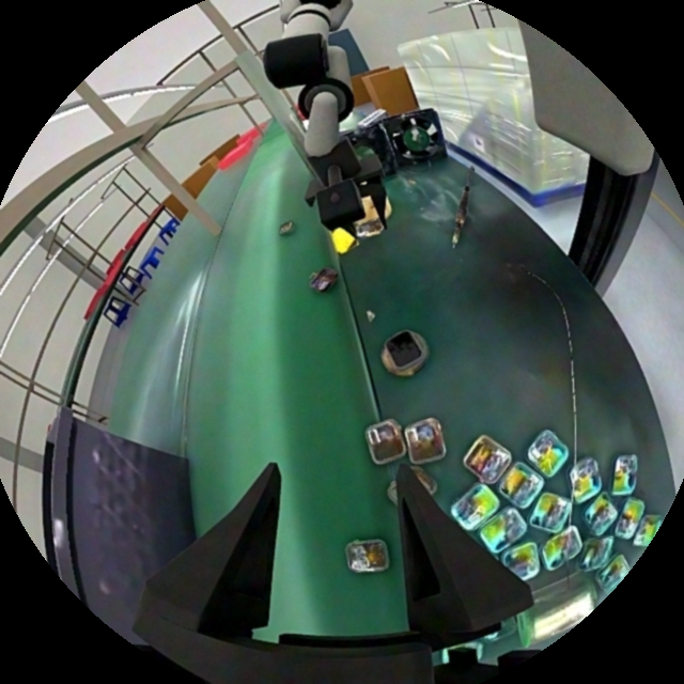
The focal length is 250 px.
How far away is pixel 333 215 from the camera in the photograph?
21.7 centimetres

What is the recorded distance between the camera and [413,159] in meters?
0.474

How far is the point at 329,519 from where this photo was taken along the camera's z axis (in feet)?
0.775

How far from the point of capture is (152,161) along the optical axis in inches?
18.40

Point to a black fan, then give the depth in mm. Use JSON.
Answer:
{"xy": [419, 142], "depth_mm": 431}

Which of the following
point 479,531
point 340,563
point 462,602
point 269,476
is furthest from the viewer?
point 340,563

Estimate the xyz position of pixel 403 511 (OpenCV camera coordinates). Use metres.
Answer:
(0.026, 0.071, 0.088)

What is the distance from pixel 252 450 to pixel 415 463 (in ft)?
0.725

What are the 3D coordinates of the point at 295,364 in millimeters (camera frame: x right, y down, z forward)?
(-66, 33, 354)

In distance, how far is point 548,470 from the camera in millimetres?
164

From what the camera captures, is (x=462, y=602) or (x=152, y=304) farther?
(x=152, y=304)

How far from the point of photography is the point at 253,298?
0.473m

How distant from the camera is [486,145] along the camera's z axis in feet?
3.601

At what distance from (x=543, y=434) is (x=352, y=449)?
0.675 ft

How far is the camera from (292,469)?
0.283 metres

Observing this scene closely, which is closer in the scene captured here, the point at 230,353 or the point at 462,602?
the point at 462,602

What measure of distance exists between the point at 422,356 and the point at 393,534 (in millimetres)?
196

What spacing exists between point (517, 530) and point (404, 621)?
0.507 ft
